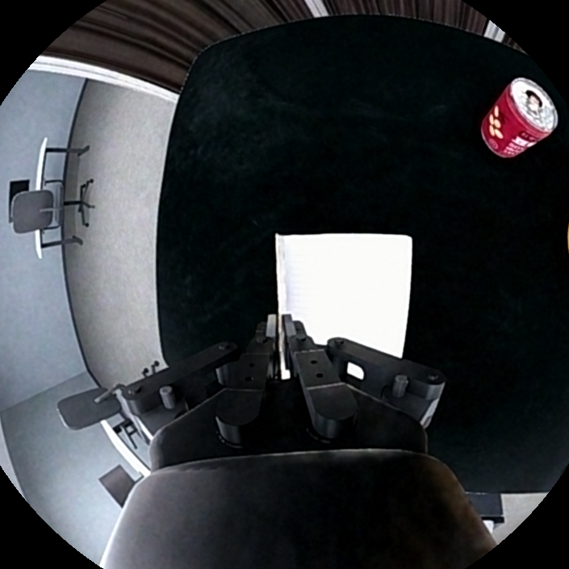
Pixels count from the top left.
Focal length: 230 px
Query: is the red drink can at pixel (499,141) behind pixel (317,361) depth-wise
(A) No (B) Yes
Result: (B)
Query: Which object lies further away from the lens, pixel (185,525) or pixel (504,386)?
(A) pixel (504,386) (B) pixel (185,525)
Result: (A)
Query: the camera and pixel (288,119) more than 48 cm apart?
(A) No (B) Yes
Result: (A)
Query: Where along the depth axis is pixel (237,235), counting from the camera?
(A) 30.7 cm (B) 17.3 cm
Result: (A)
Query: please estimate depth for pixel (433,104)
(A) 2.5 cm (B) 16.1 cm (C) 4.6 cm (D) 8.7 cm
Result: (B)
